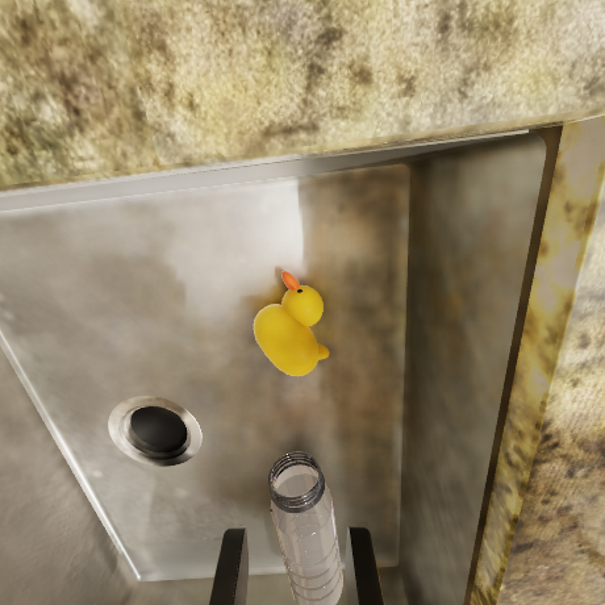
Which is the far one, the clear plastic bottle at (305, 485) or the yellow rubber duck at (274, 328)? Answer in a sentence.
The clear plastic bottle lies farther out.
Which is the far one, pixel (479, 111) or pixel (147, 338)? Answer in a sentence.
Pixel (147, 338) lies farther out.
Which is the far one, pixel (50, 95) or pixel (556, 274)? Answer in a sentence.
Pixel (556, 274) lies farther out.
Which is the far one, pixel (363, 571) or pixel (284, 233)? Answer in a sentence.
Pixel (284, 233) lies farther out.
Please report the distance between the lens and pixel (443, 317). Tell me briefly.
19.1 centimeters from the camera.
For the log: distance between pixel (443, 317) and the clear plastic bottle at (305, 485)? Answer in a sentence.
I get 29.1 centimeters.
